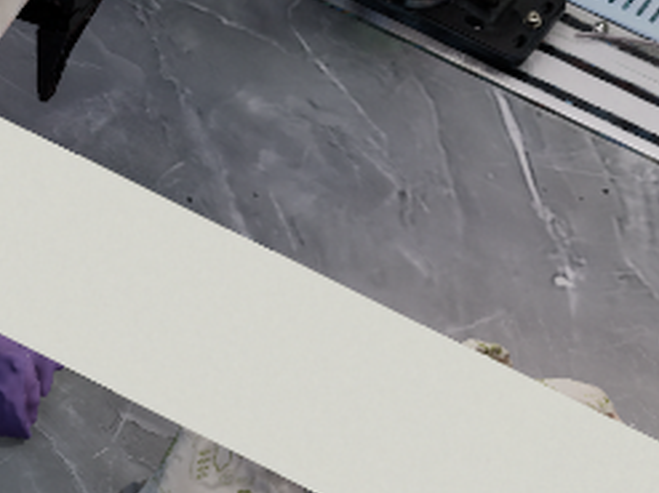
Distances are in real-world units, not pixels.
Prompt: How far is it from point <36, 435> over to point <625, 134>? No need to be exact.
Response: That's roughly 0.5 m.

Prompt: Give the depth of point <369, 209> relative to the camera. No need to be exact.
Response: It's roughly 4.8 m from the lens.

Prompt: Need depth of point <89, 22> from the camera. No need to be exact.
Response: About 4.9 m from the camera.

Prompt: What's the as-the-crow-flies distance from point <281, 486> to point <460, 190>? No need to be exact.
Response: It comes to 0.4 m.

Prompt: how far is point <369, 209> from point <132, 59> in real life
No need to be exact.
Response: It's about 0.2 m.

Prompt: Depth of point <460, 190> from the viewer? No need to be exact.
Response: Its depth is about 4.8 m.

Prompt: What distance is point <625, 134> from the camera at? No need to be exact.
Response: Roughly 4.9 m.

